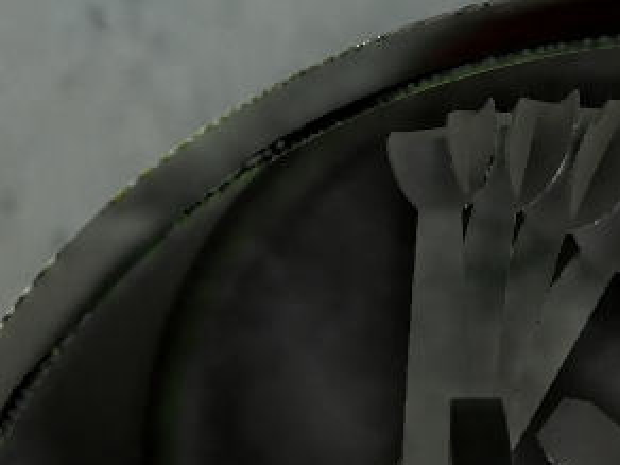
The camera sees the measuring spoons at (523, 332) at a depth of 0.203 m.
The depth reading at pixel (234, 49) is 0.216 m.
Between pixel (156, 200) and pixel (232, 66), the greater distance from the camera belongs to pixel (232, 66).
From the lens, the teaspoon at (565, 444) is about 0.206 m away.
